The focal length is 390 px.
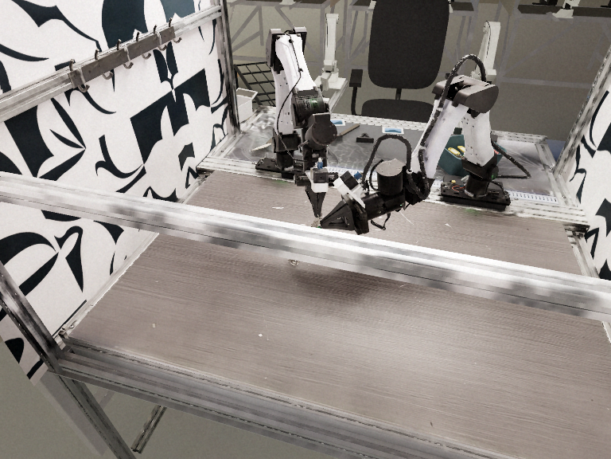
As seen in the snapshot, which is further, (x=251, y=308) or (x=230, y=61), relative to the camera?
(x=230, y=61)

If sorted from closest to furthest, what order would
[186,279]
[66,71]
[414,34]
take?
[66,71], [186,279], [414,34]

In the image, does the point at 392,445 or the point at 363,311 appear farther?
the point at 363,311

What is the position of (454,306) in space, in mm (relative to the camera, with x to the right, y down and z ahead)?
(341, 175, 882)

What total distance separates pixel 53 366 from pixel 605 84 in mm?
1628

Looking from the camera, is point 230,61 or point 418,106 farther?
point 418,106

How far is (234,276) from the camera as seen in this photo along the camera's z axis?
3.139 feet

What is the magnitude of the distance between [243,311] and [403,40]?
7.203ft

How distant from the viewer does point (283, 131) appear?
1185 millimetres

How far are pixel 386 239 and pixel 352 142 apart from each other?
0.585 metres

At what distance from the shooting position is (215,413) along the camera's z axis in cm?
78.5

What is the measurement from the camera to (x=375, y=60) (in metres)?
2.495

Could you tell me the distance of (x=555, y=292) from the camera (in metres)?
0.374

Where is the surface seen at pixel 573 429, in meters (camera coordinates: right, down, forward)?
(0.464, 0.345, 0.670)

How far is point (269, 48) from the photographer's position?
101.8 cm

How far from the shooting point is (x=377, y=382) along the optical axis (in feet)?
2.430

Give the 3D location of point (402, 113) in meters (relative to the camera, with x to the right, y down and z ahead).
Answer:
(0.612, -0.733, 2.448)

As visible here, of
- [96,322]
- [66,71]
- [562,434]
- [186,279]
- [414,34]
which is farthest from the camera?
[414,34]

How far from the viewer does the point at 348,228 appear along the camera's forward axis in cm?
94.0

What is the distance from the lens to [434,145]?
35.53 inches

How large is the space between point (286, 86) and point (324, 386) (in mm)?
795

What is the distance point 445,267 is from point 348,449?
0.498 m

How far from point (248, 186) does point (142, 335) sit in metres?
0.605
